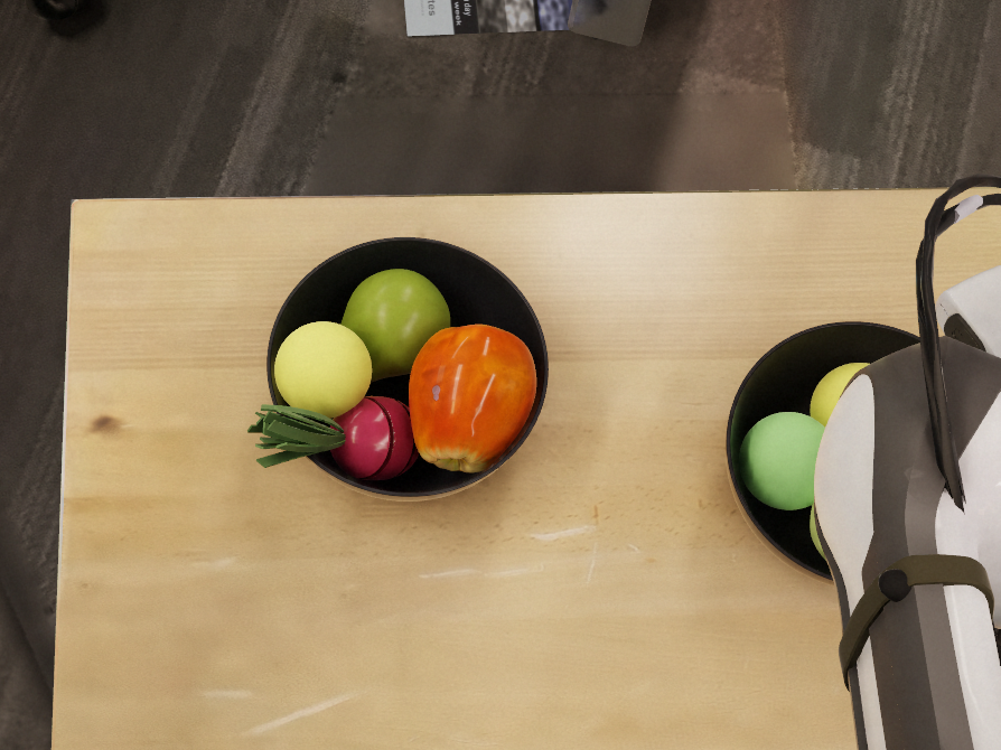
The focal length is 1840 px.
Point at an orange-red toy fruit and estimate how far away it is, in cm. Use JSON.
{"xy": [476, 424], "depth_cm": 108.2}
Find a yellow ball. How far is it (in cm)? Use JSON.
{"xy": [324, 383], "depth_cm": 108.6}
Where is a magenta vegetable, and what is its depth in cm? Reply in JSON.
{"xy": [352, 436], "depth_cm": 109.9}
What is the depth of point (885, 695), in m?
0.596
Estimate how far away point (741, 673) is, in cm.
112.0
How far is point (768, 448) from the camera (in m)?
1.114
